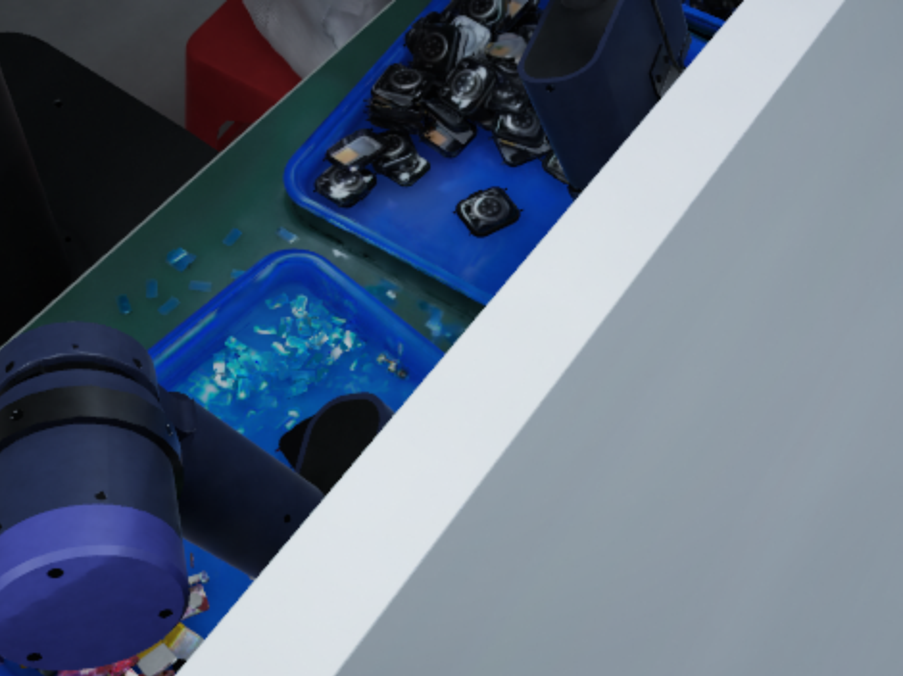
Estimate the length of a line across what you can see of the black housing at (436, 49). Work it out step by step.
Actual span ≈ 4.0 cm
Edges: (428, 72), (445, 25)
Apparent span = sqrt((445 - 428)^2 + (72 - 25)^2) = 50 px
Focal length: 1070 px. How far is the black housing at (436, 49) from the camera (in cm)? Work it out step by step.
Distance = focal length * actual span / apparent span = 1070 * 4.0 / 50 = 85.6 cm
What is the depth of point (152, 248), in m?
0.775
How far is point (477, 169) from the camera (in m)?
0.835
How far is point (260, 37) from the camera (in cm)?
132.6
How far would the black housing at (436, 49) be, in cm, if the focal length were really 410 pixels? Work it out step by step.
Distance = focal length * actual span / apparent span = 410 * 4.0 / 50 = 32.8 cm
